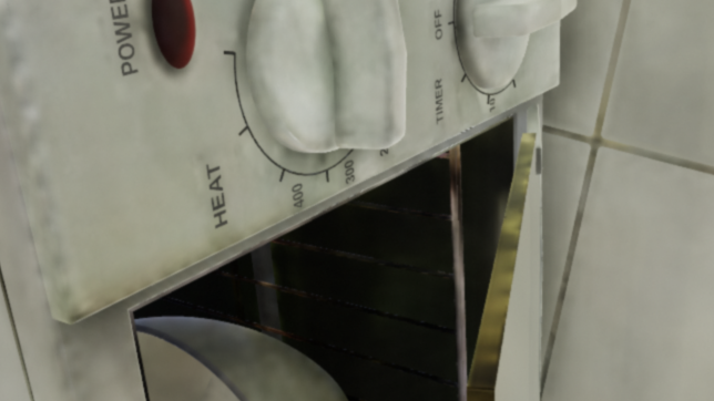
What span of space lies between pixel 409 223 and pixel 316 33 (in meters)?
0.138

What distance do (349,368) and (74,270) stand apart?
20.8 centimetres

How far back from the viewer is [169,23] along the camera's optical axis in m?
0.127

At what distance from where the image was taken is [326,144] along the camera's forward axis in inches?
6.17

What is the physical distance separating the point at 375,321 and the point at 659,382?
4.08 inches

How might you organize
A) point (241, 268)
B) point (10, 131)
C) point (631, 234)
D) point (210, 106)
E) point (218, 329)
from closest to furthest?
point (10, 131)
point (210, 106)
point (218, 329)
point (631, 234)
point (241, 268)

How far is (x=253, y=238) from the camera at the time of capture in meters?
0.157

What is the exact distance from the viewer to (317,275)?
1.018ft

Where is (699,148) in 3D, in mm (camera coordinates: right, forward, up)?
(107, 261, 16)

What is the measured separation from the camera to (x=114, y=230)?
4.87 inches

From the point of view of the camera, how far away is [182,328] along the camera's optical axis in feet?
0.762

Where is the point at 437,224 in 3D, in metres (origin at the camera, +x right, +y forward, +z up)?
(0.027, 0.271, -0.008)

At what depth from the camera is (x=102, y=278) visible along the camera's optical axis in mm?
123

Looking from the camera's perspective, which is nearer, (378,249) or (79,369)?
(79,369)

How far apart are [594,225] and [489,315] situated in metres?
0.186

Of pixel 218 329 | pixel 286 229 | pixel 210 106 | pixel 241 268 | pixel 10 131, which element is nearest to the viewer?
pixel 10 131

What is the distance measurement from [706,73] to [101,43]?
19.8 centimetres

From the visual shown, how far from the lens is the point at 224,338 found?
233 mm

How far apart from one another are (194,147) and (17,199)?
30 mm

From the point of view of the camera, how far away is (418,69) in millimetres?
189

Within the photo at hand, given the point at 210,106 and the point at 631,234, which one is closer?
the point at 210,106

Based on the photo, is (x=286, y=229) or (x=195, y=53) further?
(x=286, y=229)

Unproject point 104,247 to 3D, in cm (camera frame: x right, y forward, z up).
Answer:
(-3.9, 12.2, -0.7)
